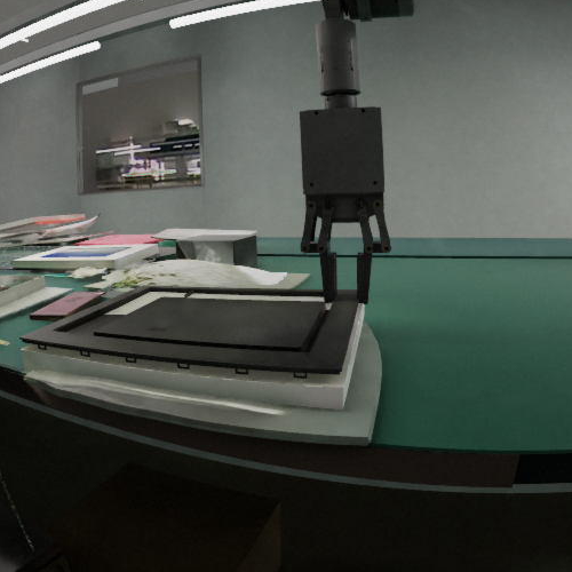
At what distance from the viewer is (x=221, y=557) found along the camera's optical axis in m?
0.733

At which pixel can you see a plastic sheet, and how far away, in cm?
(152,275), 72.7 cm

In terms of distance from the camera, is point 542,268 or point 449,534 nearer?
point 542,268

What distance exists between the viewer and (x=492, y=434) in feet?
0.926

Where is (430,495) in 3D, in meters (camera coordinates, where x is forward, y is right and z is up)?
(1.195, 0.430, -0.623)

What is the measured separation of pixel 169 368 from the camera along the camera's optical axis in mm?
350

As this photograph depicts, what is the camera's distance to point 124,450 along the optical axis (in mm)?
1465

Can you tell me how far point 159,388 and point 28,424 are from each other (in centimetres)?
160.6

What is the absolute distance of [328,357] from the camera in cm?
33.9

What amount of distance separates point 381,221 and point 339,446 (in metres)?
0.265

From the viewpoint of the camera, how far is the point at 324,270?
51.0cm

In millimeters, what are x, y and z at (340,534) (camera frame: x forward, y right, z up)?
(1066, 150, -657)

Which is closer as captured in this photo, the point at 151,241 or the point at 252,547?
the point at 252,547

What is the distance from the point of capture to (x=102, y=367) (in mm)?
359

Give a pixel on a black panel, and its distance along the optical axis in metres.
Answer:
(235, 339), 0.389 metres

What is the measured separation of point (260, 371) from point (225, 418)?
0.176ft

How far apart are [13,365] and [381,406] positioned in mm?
366

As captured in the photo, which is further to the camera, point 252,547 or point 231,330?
point 252,547

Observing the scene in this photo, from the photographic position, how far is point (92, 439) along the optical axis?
1.513 m
